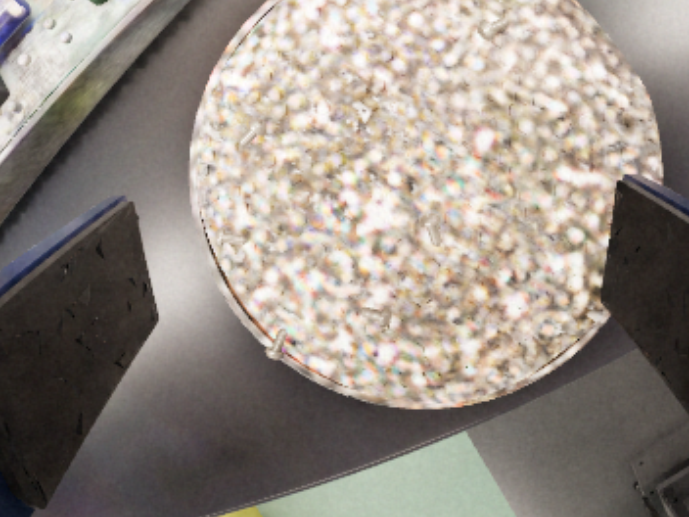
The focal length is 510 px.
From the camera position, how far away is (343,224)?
0.141 metres

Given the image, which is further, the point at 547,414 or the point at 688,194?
the point at 547,414

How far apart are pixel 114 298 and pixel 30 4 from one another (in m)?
0.140

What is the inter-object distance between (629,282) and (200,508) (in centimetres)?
18.7

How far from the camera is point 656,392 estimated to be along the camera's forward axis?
0.546 meters

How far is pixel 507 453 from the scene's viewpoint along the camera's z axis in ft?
1.923

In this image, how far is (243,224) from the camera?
0.141 meters

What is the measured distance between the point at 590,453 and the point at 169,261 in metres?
0.606

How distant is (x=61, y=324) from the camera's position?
61 mm

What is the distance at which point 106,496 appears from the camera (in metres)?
0.198

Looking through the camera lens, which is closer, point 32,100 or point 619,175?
point 619,175

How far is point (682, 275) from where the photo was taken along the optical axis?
2.45 inches

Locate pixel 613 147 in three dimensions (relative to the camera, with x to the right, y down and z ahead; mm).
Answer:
(69, -29, 115)

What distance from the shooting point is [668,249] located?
0.066 metres

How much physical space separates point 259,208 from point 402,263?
0.140 feet

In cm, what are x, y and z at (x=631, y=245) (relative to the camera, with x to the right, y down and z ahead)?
(5.0, -0.2, 7.8)

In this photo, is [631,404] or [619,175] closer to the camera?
[619,175]

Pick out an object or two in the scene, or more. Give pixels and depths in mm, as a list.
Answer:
- grey circuit board case [22,36]: 143 mm
